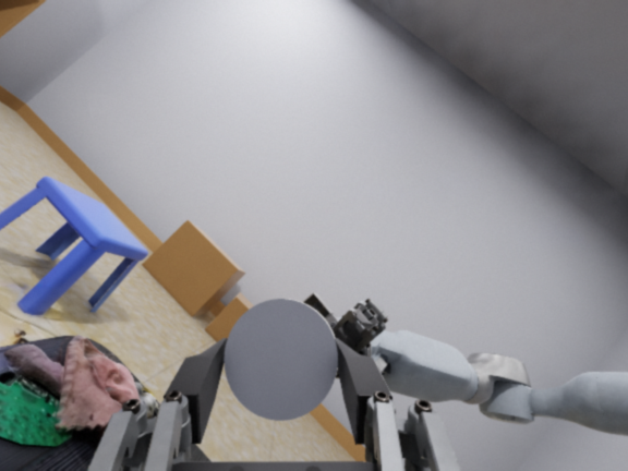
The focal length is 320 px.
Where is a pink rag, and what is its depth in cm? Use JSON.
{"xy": [85, 390], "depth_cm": 32.0}
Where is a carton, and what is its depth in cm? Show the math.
Pixel: (203, 274)
Endpoints: (165, 242), (221, 297)
Size in the image = sqrt((221 - 165)^2 + (297 - 242)^2) = 78 px
Actual size: about 49.3 cm
Depth = focal length * actual size / size in the image = 320 * 49.3 / 78 = 202.3 cm
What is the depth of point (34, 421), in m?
0.28
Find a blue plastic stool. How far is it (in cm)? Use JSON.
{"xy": [103, 229], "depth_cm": 88.8}
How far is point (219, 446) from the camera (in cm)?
100.2
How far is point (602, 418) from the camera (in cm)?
47.6
